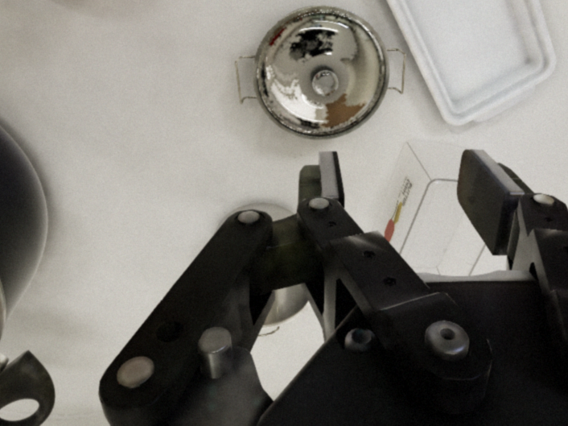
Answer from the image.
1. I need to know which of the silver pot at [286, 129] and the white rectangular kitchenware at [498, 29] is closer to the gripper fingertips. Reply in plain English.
Looking at the silver pot at [286, 129] and the white rectangular kitchenware at [498, 29], the one closer to the robot's fingers is the silver pot.
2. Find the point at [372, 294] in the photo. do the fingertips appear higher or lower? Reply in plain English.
In the photo, the fingertips appear higher than the point at [372, 294].
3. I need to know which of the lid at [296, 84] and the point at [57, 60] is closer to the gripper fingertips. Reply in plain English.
Looking at the lid at [296, 84] and the point at [57, 60], the one closer to the robot's fingers is the lid at [296, 84].
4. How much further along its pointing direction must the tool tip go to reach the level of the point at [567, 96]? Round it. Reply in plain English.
The point at [567, 96] lies ahead of the gripper tips, along the gripper axis, by 0.23 m.
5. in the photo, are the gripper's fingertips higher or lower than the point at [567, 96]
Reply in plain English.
In the photo, the gripper's fingertips appear lower than the point at [567, 96].
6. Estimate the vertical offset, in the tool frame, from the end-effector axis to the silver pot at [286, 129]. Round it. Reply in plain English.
The TCP, moving up or down in the gripper's frame to center on the silver pot at [286, 129], needs to go 0.05 m down.
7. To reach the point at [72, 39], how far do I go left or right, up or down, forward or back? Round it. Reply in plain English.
The TCP reaches the point at [72, 39] after a tool-frame translation of 0.20 m to the left, 0.02 m up and 0.20 m forward.
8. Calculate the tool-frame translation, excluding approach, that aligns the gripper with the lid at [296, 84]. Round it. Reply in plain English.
In the end effector's frame, pointing the fingers straight at the lid at [296, 84] calls for a shift of 0.04 m to the left and 0.01 m down.
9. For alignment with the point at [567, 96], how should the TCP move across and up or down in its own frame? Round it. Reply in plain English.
Aligning the claw with the point at [567, 96] in the tool frame takes 0.20 m to the right and 0.04 m down.
